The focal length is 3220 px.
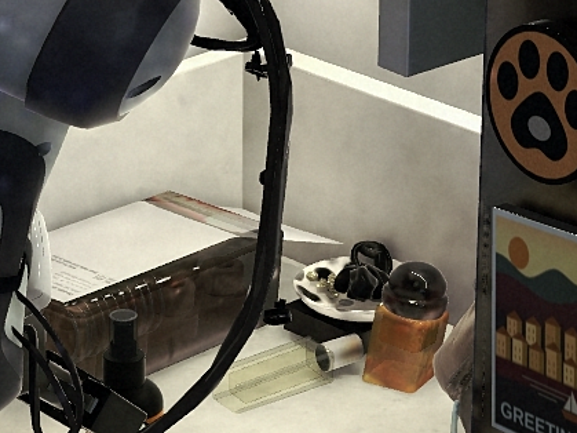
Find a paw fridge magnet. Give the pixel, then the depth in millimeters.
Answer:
(563, 106), 1152 millimeters

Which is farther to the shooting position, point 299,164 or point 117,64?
point 299,164

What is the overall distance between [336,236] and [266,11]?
3.114 ft

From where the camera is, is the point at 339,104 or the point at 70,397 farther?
the point at 339,104

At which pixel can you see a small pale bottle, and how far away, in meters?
(295, 368), 2.175 meters

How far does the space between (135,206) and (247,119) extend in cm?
12.5

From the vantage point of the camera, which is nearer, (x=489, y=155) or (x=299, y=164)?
(x=489, y=155)

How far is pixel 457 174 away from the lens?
224.3 centimetres

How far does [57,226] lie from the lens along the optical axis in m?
2.276

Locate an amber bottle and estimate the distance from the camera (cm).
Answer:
(397,350), 218.6 cm

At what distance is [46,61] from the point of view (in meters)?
1.371

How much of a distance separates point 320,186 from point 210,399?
0.773ft

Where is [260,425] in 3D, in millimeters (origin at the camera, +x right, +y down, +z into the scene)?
(-18, 139, 2144)

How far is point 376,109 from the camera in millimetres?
2283

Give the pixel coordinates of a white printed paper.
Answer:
[105, 264]

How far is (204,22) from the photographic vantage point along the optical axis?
235.1 cm

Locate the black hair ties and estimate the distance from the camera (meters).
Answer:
(353, 284), 2.240 meters

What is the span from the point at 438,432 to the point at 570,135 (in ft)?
3.280

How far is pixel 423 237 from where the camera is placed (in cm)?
228.6

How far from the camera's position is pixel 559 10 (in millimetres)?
1157

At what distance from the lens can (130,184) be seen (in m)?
2.317

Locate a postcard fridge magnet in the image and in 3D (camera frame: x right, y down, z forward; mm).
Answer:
(532, 286), at (90, 26, 1192)

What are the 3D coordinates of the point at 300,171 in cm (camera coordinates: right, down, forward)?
(0.9, -3.3, 235.8)
